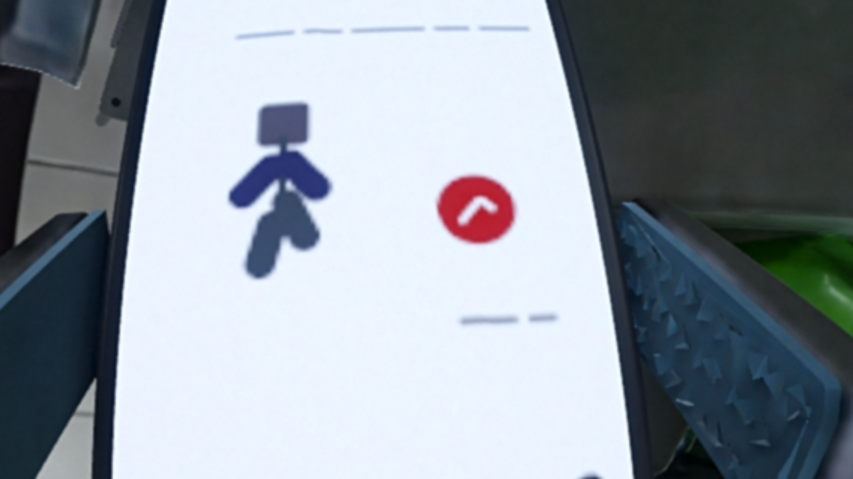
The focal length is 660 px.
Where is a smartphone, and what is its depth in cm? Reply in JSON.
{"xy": [359, 350], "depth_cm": 8.4}
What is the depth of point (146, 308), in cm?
8.7
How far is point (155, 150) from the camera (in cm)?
9.6
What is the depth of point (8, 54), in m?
0.16
